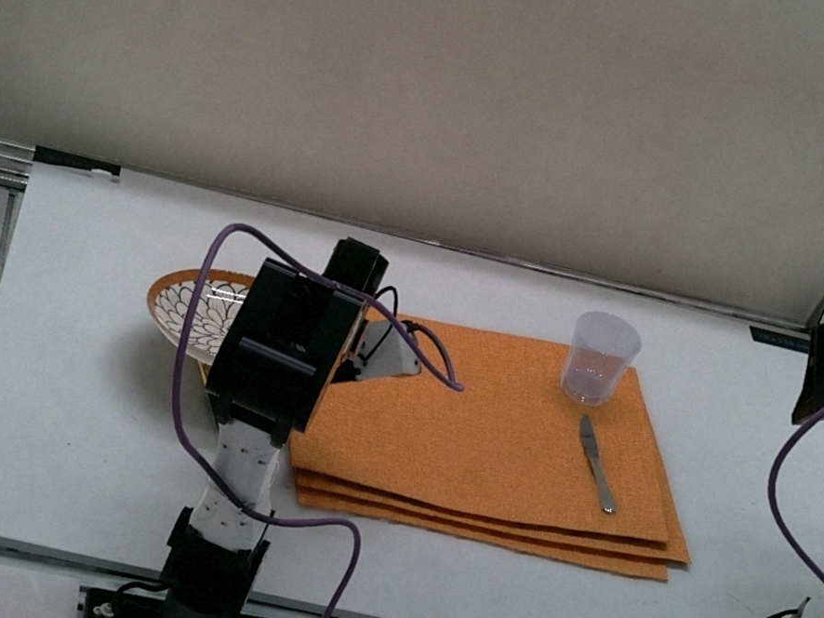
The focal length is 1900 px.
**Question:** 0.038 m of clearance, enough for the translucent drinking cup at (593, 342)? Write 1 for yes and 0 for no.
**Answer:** 0

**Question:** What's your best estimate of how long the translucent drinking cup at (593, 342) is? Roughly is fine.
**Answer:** roughly 0.1 m

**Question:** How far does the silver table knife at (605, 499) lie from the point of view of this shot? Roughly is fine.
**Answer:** roughly 2.2 m

